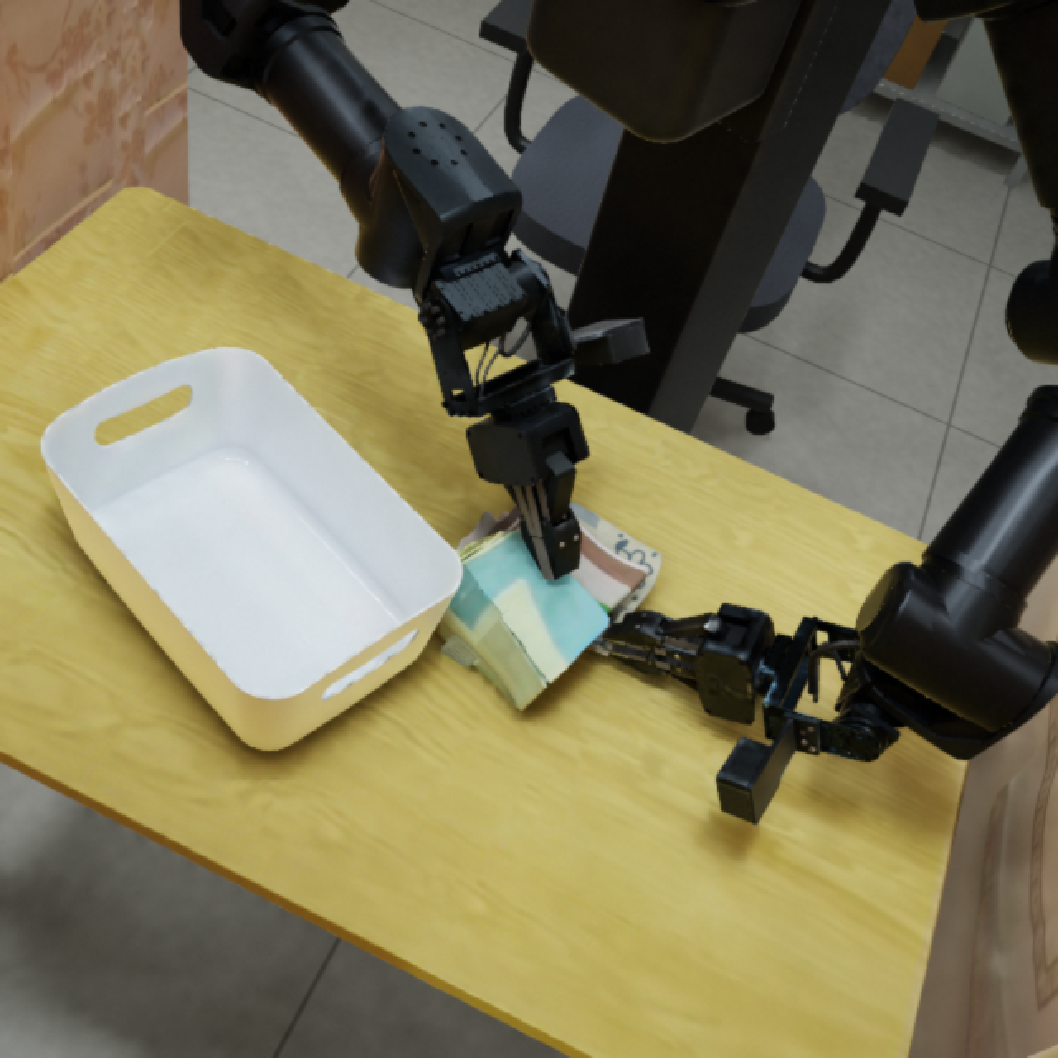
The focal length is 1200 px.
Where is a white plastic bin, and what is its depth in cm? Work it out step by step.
Pixel: (266, 513)
Opposite edges: (120, 380), (381, 684)
Apparent size = sqrt((381 - 120)^2 + (684 - 380)^2) = 401 px
Real size ≈ 31.9 cm
Depth = focal length * real size / apparent size = 1200 * 31.9 / 401 = 95.5 cm
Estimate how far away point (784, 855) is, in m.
0.95
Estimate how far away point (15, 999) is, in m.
1.45
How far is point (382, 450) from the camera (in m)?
1.12
